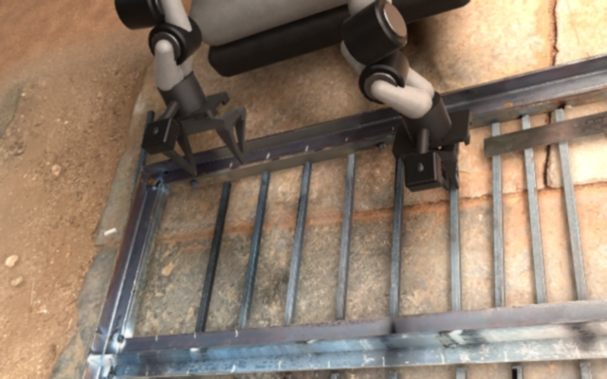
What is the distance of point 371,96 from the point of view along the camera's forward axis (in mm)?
821

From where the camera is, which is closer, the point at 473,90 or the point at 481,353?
the point at 481,353

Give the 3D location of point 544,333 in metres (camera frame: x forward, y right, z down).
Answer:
(0.729, 0.270, 0.161)

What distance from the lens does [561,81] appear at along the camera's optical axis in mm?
899

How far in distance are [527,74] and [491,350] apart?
384 mm

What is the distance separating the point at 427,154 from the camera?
2.620ft

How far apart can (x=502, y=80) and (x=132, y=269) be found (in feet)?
2.230

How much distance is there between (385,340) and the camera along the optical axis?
809 millimetres

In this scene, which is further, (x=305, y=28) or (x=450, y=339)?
(x=305, y=28)

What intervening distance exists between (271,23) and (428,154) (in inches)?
17.10

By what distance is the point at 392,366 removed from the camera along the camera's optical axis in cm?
81.1

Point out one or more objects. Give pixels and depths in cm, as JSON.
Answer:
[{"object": "grey steel try square", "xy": [530, 136], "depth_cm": 89.6}, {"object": "grey metal bar", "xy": [340, 292], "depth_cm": 92.1}]

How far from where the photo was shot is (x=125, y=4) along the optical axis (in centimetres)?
84.0

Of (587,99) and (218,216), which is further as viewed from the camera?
(218,216)

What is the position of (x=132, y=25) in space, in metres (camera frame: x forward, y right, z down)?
(0.860, -0.226, -0.217)

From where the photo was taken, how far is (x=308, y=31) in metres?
1.099

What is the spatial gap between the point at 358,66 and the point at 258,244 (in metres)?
0.366

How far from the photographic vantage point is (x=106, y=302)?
1.085 meters
